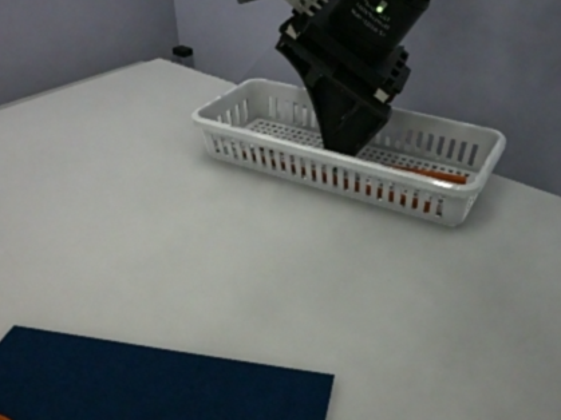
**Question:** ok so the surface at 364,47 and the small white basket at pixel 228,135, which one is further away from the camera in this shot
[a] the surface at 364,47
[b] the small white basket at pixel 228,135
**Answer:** b

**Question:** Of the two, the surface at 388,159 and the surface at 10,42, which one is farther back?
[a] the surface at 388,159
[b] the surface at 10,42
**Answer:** b

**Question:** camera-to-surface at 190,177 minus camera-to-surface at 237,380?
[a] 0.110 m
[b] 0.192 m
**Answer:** b

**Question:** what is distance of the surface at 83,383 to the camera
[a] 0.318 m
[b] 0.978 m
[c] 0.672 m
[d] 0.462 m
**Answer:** a

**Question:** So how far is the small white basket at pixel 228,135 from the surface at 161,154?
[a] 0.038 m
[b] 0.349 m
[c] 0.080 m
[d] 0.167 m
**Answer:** c

